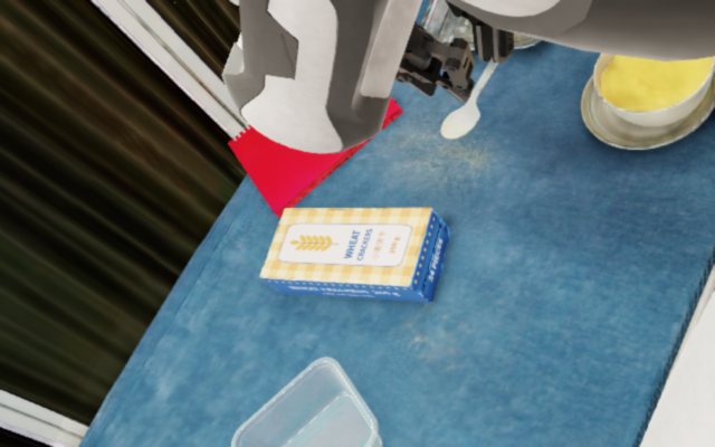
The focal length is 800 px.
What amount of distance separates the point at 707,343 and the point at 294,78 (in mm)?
218

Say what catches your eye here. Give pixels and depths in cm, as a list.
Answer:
- white spoon (458,124): 77.5 cm

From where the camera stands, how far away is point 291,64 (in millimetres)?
373

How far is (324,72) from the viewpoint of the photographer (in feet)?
1.23

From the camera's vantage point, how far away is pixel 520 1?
10.2cm

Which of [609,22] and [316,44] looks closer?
[609,22]

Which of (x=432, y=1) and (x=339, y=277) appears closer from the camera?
(x=339, y=277)

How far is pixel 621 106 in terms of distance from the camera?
0.82 metres

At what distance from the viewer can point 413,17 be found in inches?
18.72

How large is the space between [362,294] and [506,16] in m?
0.80

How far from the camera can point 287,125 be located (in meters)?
0.45

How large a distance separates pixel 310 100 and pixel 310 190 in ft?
2.08

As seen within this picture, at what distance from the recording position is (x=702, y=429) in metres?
0.30

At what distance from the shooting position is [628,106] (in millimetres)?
818

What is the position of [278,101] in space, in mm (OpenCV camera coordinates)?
(-42, -66, 428)

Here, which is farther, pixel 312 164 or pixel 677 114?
pixel 312 164

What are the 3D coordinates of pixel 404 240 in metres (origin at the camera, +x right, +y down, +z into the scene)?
(0.052, 0.019, 0.869)

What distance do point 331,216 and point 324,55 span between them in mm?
587
